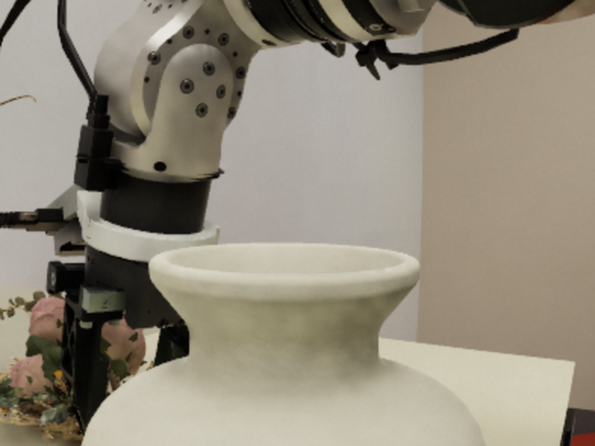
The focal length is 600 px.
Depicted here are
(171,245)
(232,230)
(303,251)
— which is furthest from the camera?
(232,230)

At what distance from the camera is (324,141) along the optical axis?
181.2 cm

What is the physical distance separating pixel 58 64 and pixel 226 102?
0.82 metres

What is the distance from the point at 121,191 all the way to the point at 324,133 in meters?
1.59

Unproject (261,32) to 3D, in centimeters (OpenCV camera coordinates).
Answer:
(-1.4, -7.5, 22.9)

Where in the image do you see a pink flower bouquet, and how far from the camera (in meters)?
(28, 390), 0.316 meters

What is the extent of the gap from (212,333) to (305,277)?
1.9 centimetres

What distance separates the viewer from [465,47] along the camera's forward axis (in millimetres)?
202

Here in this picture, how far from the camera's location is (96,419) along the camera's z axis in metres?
0.09

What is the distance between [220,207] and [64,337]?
1.11 meters

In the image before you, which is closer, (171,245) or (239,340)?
(239,340)

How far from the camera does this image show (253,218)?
4.908 feet

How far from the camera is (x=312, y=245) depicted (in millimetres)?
121

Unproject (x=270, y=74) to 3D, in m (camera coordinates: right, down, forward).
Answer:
(-0.071, -0.384, 1.531)

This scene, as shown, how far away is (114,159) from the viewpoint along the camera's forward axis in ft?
0.79

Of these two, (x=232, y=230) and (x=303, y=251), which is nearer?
(x=303, y=251)

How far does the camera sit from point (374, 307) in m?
0.09

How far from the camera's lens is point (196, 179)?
9.89 inches
